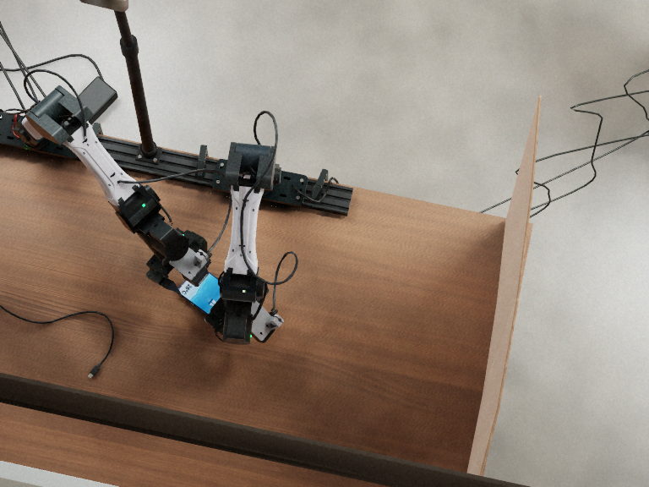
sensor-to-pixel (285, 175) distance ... 441 cm
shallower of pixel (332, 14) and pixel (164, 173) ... pixel (164, 173)
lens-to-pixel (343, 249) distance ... 440 cm
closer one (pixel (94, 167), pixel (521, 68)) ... pixel (94, 167)
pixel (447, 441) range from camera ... 427 cm
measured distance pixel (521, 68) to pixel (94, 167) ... 162 cm
